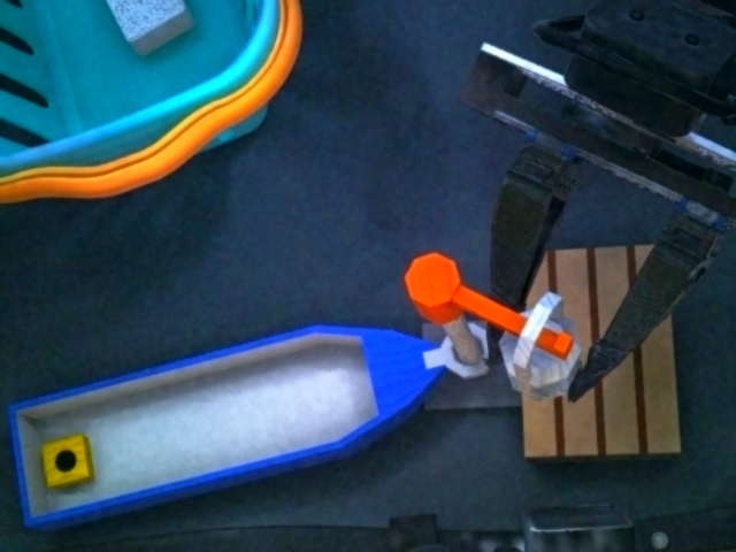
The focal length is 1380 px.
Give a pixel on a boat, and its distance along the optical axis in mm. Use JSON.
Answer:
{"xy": [254, 434], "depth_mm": 698}

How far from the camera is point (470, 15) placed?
29.20 inches

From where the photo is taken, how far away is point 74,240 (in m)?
0.75

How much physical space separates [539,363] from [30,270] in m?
0.33

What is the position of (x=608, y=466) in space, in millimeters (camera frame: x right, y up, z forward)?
(116, -92, 669)

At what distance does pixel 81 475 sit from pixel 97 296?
0.10 meters

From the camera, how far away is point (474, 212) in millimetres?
713

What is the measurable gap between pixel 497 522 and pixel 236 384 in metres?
0.15

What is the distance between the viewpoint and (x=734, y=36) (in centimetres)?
47.3

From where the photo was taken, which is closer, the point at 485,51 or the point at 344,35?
the point at 485,51

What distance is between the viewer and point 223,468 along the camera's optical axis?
0.70 metres

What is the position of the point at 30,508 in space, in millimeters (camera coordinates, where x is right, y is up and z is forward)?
(-167, -115, 683)

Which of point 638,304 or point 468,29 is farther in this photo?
point 468,29

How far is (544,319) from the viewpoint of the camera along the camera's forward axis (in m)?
0.50

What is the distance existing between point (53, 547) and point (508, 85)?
338mm

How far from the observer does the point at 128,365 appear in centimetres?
72.4

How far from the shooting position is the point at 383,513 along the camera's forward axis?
681 millimetres
